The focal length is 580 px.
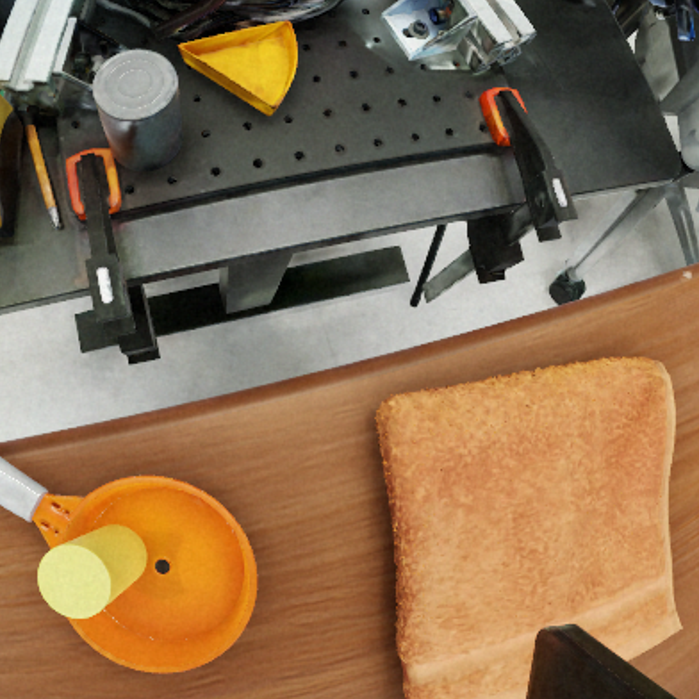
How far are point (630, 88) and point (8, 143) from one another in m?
0.462

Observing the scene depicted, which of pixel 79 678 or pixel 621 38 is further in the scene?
pixel 621 38

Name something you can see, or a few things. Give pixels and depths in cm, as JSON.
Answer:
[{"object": "orange folded towel", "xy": [491, 501], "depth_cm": 27.4}, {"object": "orange toy frying pan", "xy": [156, 617], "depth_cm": 24.4}, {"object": "yellow block", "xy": [104, 575], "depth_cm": 18.9}]

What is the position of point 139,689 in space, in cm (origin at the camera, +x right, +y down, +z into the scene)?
(-9.7, 17.2, 24.4)

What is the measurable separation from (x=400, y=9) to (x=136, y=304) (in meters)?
0.266

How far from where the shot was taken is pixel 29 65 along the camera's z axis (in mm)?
258

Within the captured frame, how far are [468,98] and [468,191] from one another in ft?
0.213

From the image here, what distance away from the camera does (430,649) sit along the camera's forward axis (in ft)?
0.823

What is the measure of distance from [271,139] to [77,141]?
11.6 centimetres

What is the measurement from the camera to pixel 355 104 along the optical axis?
34.1 cm

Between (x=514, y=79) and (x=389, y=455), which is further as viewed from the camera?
(x=514, y=79)

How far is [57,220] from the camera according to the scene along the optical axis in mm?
298

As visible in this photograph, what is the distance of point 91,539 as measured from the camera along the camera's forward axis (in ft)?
0.673

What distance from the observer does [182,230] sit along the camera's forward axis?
318mm

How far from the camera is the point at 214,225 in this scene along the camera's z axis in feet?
1.059

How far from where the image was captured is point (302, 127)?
1.085 feet

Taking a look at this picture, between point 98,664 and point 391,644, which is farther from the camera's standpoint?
point 391,644

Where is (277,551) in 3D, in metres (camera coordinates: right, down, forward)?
(-0.032, 0.098, 0.268)
